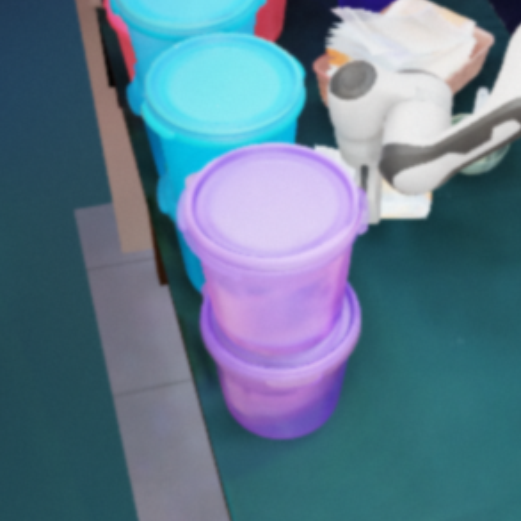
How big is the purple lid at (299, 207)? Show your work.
Real span ≈ 20.9 cm
Opposite edges: (183, 207), (362, 207)
Apparent span = 362 − 183 = 179 px
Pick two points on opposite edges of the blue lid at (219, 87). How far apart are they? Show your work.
Real span ≈ 20.7 cm
Opposite edges: (144, 87), (303, 87)
Apparent span = 303 − 144 = 159 px
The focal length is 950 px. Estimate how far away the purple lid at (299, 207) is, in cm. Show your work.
Distance = focal length × real span ÷ apparent span = 950 × 20.9 ÷ 179 = 110.9 cm
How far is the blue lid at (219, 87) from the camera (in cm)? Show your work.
Distance = focal length × real span ÷ apparent span = 950 × 20.7 ÷ 159 = 123.7 cm
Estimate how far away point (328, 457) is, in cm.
134.3
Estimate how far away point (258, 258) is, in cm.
105.1
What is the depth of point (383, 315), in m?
1.497
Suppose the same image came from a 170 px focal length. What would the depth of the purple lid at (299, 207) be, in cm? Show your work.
Distance = focal length × real span ÷ apparent span = 170 × 20.9 ÷ 179 = 19.8 cm
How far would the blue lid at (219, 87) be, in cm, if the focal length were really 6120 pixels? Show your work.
Distance = focal length × real span ÷ apparent span = 6120 × 20.7 ÷ 159 = 796.8 cm
